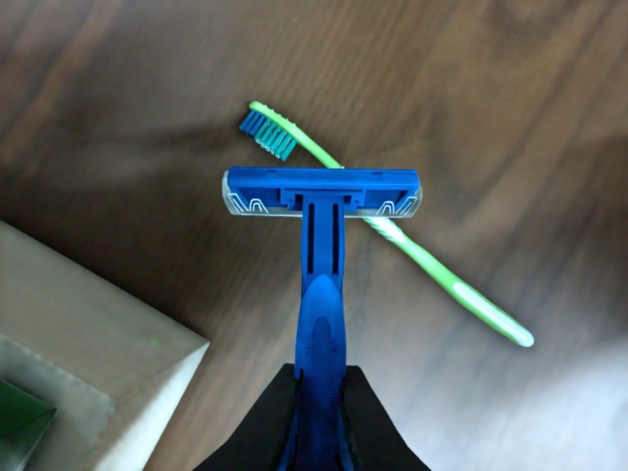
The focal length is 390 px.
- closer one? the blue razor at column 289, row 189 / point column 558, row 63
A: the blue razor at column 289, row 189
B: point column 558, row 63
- A: the blue razor at column 289, row 189
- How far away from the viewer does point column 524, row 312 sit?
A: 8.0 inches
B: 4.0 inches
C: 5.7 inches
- A: 8.0 inches
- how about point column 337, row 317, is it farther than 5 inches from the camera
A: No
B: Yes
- A: No
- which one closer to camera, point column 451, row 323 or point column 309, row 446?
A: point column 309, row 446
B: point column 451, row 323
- A: point column 309, row 446
